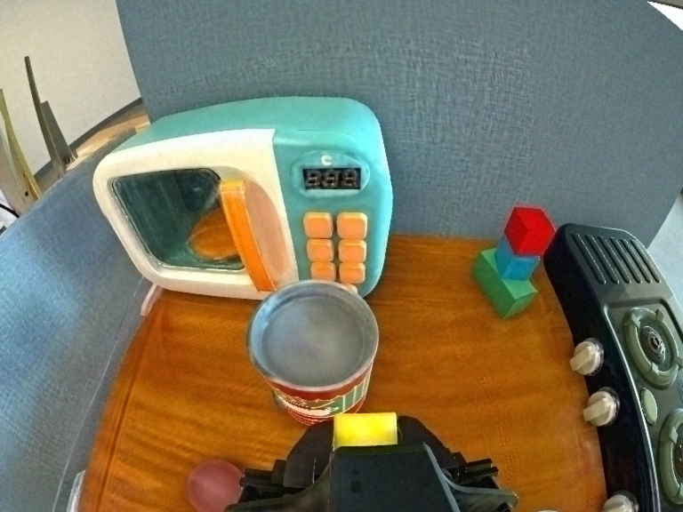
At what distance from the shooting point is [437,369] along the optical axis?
0.21 meters

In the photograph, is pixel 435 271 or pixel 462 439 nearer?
pixel 462 439

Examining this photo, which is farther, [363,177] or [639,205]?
[639,205]

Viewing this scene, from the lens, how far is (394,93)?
0.709ft

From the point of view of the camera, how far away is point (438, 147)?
0.25 m

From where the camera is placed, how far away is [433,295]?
261mm

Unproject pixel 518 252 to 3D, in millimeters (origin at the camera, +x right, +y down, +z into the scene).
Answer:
(141, -3, 210)

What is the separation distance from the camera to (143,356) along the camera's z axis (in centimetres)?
21.3

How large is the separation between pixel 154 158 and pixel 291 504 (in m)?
0.19

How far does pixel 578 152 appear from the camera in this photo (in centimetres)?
22.2

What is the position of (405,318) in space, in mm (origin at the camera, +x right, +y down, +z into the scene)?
(55, 53, 245)

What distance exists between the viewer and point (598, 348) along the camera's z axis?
175 millimetres

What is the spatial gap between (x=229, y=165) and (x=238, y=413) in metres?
0.17

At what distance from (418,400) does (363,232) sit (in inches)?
5.03

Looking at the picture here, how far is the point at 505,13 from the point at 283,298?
0.873 ft

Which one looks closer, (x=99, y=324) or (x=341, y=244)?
(x=341, y=244)

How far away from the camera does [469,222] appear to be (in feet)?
1.00
